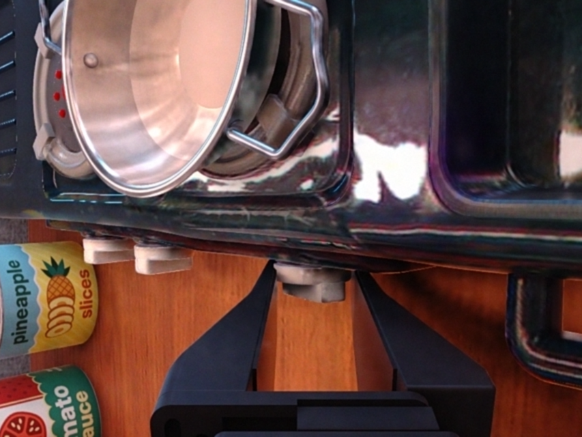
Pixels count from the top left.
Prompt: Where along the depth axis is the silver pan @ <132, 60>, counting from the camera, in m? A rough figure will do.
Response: 0.22 metres

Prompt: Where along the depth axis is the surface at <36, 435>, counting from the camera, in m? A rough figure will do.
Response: 0.33 metres

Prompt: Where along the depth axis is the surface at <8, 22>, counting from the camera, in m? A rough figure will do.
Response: 0.34 metres

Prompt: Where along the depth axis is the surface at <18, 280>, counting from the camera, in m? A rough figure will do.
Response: 0.33 metres

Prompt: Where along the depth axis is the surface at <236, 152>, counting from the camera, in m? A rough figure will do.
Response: 0.19 metres

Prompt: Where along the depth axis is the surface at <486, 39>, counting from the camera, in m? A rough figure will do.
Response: 0.15 metres

